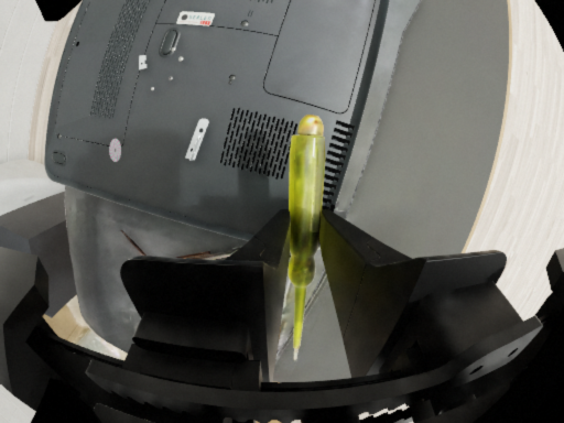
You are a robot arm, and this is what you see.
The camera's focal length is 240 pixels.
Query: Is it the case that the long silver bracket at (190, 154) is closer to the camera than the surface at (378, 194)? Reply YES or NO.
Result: YES
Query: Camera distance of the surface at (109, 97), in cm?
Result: 12.6 centimeters
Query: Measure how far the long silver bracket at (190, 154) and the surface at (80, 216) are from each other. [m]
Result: 0.161 meters
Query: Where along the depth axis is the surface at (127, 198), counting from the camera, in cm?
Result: 14.6 centimeters
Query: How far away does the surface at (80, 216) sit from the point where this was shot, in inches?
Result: 7.4 inches
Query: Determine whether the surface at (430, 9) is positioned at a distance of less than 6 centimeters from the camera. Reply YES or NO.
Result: NO
